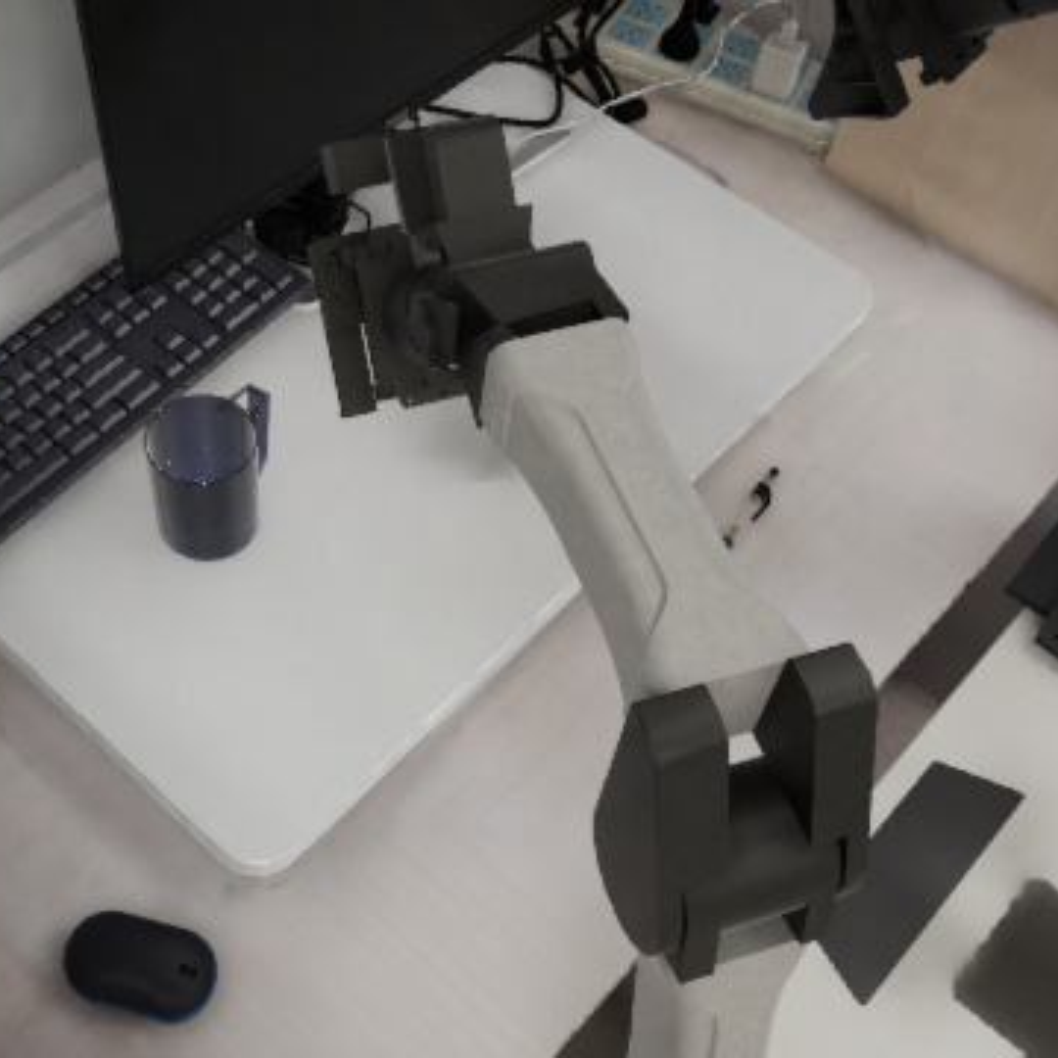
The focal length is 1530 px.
| max dimension of the mouse | 9.5 cm |
| the mouse physical width | 5.8 cm |
